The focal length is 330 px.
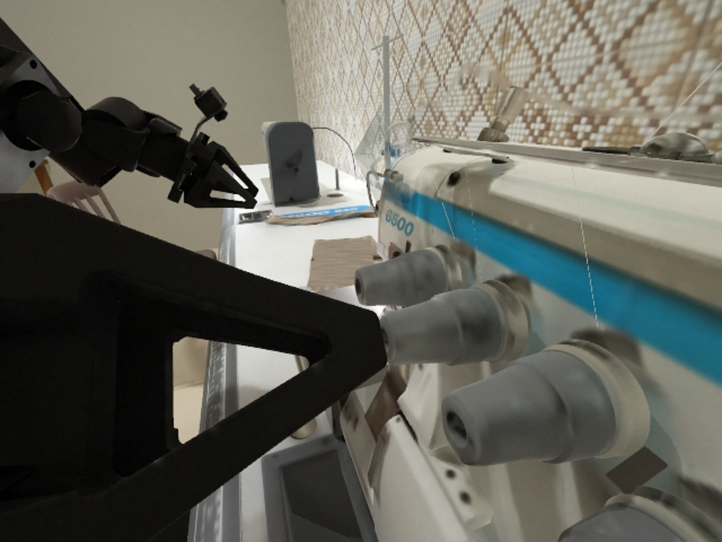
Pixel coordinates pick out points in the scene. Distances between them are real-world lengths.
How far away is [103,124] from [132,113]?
4.5 centimetres

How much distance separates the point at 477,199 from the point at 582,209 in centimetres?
4.2

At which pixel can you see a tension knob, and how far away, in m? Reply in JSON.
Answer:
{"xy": [425, 334], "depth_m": 0.094}

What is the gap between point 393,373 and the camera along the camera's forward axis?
0.21 m

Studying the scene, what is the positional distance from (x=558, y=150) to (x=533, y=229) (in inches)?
1.11

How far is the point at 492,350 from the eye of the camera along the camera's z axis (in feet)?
0.32

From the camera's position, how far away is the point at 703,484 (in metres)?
0.07

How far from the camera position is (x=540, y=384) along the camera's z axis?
0.07 metres

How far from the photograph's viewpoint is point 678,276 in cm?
7.2

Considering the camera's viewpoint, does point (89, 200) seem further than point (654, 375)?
Yes

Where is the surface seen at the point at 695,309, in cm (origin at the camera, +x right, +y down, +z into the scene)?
(7.1, 0.8, 6.9)

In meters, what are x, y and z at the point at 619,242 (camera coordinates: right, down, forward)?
(0.067, -0.007, 0.084)

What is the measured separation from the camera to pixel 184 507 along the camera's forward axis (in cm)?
5.4

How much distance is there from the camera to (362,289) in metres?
0.12

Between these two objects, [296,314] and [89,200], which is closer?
[296,314]

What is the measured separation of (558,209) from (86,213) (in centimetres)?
12.0

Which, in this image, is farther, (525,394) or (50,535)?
(525,394)

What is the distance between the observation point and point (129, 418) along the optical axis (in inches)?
3.74
